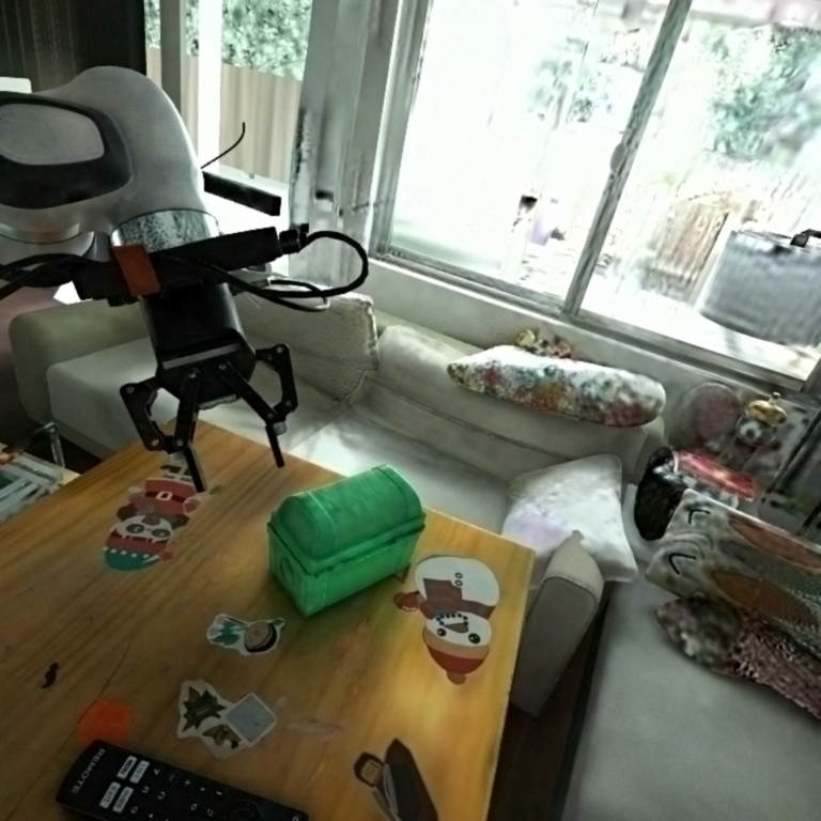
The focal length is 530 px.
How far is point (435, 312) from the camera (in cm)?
220.4
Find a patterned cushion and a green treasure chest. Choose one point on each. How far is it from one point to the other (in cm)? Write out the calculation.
Patterned cushion: pixel (771, 593), depth ≈ 123.2 cm
Green treasure chest: pixel (342, 561), depth ≈ 47.6 cm
Difference across the image ≈ 94.1 cm
Depth difference = 123.2 - 47.6 = 75.6 cm
Total distance = √(difference across the image² + depth difference²) = √(94.1² + 75.6²) = 120.7 cm
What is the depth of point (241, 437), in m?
0.708
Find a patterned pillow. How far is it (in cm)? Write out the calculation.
Pixel: (524, 387)
Edge pixels: (452, 362), (663, 408)
Span in the image = √((663 - 452)² + (408 - 362)²) = 216 px
True span ≈ 67.7 cm
Distance = focal length × true span / span in the image = 530 × 67.7 / 216 = 166.1 cm
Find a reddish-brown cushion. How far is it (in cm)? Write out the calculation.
Pixel: (774, 652)
Edge pixels: (732, 675), (763, 621)
Span in the image = √((763 - 732)² + (675 - 621)²) = 62 px
True span ≈ 14.7 cm
Distance = focal length × true span / span in the image = 530 × 14.7 / 62 = 125.7 cm
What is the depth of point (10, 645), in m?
0.416
